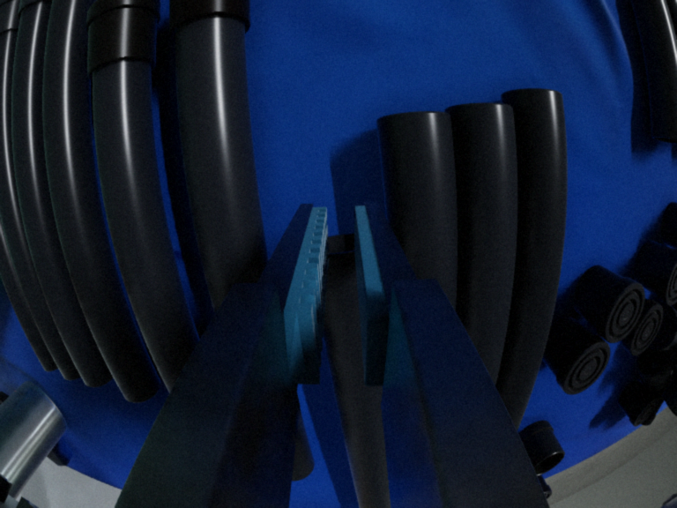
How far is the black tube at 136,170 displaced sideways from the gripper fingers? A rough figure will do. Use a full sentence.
To be in line with the black tube at 136,170, the fingertips should slide 7 cm left.
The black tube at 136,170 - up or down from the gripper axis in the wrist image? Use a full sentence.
In the wrist camera image, pointing straight at the black tube at 136,170 requires the gripper to move up.
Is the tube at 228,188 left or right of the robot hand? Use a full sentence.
With the gripper as reference, the tube at 228,188 sits to the left.
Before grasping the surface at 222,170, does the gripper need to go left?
Yes
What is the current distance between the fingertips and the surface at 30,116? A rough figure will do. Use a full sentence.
Measured from the fingertips, the surface at 30,116 is 16 cm away.
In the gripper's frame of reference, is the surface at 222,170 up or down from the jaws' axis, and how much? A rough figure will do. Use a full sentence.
For the arm to point straight at the surface at 222,170, its up/down shift in the end effector's frame is 2 cm up.
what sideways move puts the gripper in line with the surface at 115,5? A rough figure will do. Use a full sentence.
To be in line with the surface at 115,5, the fingertips should slide 8 cm left.
